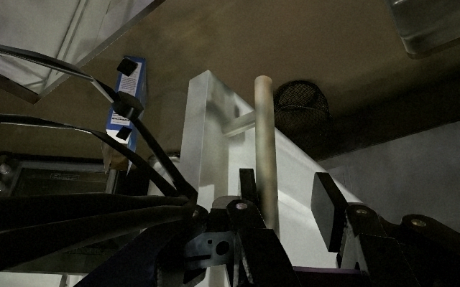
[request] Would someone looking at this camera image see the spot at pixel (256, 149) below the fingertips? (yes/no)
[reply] No.
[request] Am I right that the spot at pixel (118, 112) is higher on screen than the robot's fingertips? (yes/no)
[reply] Yes.
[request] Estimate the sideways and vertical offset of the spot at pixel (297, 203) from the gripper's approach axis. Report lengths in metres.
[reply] Move the gripper 0.03 metres right and 0.06 metres down.
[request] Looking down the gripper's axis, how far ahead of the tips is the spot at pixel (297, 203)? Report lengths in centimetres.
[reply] 8 centimetres in the pointing direction.
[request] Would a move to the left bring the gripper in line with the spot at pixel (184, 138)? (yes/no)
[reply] yes
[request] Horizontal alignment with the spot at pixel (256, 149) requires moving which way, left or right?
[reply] Confirmed: left.
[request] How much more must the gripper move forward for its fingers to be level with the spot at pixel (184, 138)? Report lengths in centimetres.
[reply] 4 centimetres or so.
